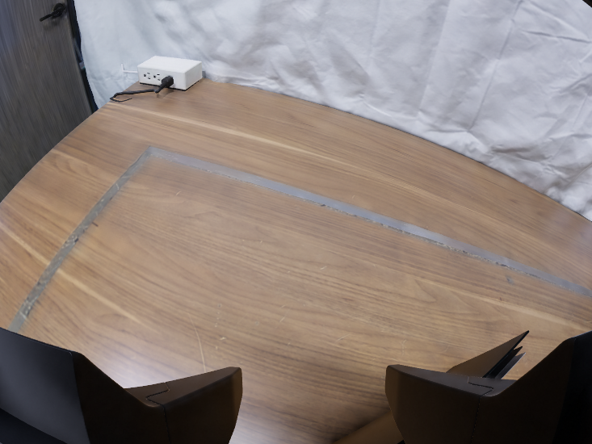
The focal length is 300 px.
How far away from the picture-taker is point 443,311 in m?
0.339

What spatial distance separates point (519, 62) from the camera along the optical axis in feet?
1.269

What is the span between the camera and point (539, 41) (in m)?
0.339

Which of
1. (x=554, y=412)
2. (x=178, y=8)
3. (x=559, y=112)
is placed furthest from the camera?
(x=178, y=8)

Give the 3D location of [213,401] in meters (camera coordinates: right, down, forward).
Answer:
(-0.021, 0.044, 0.064)

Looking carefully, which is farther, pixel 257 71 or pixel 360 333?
pixel 257 71

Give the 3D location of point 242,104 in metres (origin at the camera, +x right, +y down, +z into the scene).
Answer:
(-0.107, -0.234, 0.563)

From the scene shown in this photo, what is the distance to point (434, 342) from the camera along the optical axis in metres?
0.312

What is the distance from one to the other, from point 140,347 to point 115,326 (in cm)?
4.0

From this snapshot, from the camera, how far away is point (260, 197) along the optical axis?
1.365ft

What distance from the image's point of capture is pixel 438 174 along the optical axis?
0.509 m

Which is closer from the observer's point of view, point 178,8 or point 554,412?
point 554,412

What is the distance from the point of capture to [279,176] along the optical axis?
447mm

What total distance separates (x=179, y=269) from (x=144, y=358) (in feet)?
0.370

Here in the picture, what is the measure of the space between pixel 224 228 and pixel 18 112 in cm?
170.4

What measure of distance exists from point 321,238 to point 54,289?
353mm

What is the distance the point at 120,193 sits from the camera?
388 millimetres

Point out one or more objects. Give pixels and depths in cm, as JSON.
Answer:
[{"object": "white power strip box", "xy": [182, 74], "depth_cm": 54.5}]
